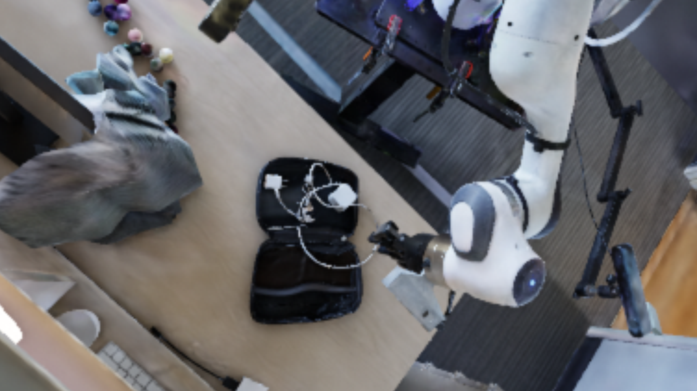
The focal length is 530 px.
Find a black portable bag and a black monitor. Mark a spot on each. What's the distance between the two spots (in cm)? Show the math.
Black portable bag: pixel (282, 299), depth ≈ 107.0 cm
Black monitor: pixel (6, 106), depth ≈ 88.5 cm
Difference in the image plane ≈ 56.6 cm
Depth difference = 107.0 - 88.5 = 18.5 cm
Total distance = √(difference in the image plane² + depth difference²) = √(56.6² + 18.5²) = 59.5 cm
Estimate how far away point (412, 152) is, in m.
1.982
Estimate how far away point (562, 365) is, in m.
2.114
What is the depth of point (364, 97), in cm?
171.3
